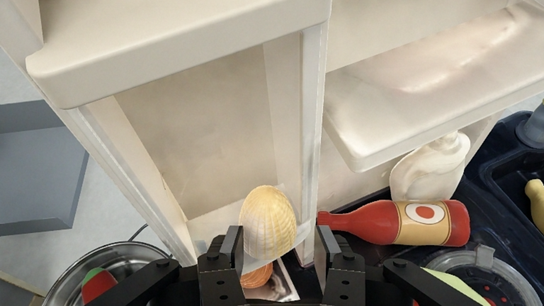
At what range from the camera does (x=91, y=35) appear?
0.08m

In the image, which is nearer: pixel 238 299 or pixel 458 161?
pixel 238 299

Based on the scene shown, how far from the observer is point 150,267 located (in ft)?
0.46

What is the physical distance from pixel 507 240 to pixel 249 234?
0.21m

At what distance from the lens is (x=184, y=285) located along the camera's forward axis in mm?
139

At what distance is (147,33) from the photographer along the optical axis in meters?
0.08

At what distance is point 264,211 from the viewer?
18.1 cm

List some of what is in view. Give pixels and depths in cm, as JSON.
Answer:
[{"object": "red ketchup bottle", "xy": [443, 225], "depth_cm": 26.0}]

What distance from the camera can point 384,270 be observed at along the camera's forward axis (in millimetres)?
141

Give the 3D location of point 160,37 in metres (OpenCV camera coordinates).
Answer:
(-0.025, -0.026, 0.082)

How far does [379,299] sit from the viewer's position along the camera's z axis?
14.0 centimetres

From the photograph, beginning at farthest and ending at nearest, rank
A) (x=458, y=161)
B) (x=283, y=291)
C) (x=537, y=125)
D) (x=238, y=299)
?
1. (x=537, y=125)
2. (x=283, y=291)
3. (x=458, y=161)
4. (x=238, y=299)

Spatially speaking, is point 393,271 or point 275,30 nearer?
point 275,30

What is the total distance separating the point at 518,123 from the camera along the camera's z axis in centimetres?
34.2

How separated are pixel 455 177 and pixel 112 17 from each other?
0.818 feet

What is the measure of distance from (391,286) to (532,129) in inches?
10.69

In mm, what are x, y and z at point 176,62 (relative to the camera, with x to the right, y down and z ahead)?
(-23, -22, 89)
